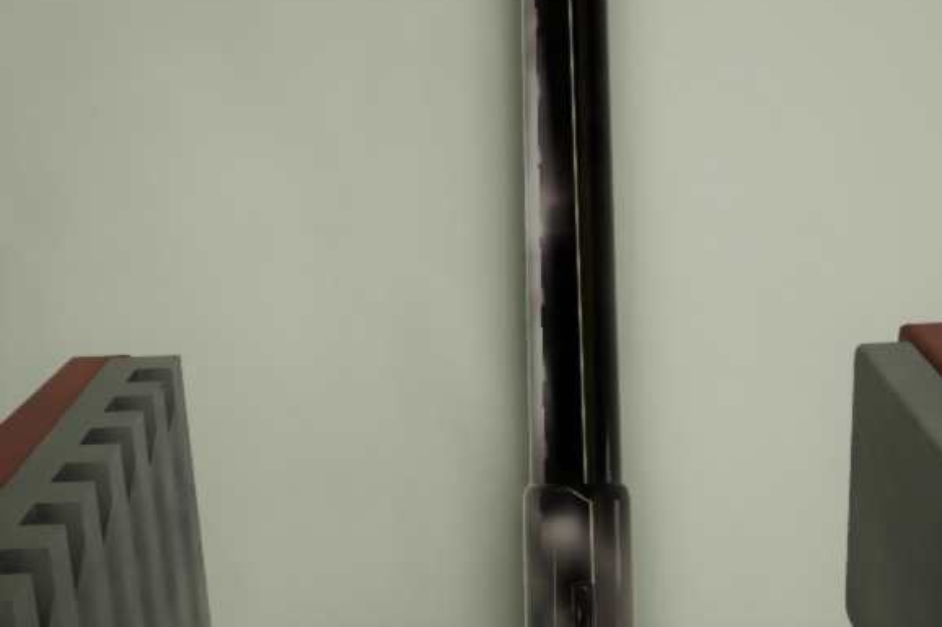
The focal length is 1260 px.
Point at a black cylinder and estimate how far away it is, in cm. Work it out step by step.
Position in the image: (567, 510)
Edge pixels: (526, 237), (615, 235)
Apparent size = sqrt((615 - 526)^2 + (237 - 235)^2) = 89 px
Real size ≈ 1.1 cm
Distance from the camera = focal length * real size / apparent size = 1260 * 1.1 / 89 = 15.6 cm
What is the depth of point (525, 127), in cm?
15.5
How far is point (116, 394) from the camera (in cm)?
6.7
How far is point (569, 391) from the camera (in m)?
0.145
